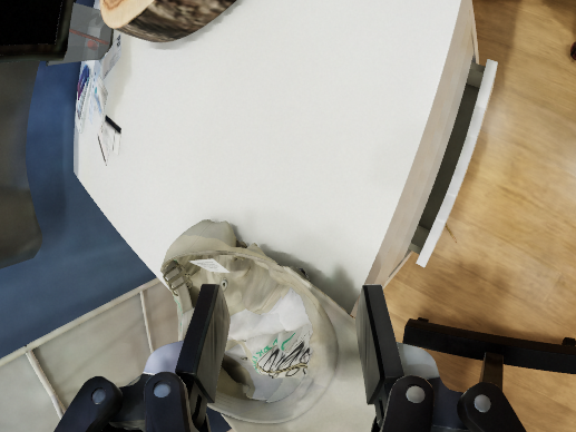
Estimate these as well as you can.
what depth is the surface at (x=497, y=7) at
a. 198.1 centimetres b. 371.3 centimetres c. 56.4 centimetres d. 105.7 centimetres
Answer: c. 56.4 centimetres
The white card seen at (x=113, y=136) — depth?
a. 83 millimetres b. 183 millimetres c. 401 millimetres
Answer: c. 401 millimetres
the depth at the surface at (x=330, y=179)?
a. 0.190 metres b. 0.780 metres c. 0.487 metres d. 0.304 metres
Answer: a. 0.190 metres
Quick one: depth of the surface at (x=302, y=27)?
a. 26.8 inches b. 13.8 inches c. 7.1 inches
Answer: c. 7.1 inches
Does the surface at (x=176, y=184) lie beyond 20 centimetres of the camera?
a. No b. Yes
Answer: b. Yes
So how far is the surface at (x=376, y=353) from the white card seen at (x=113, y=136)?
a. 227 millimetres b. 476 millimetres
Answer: b. 476 millimetres
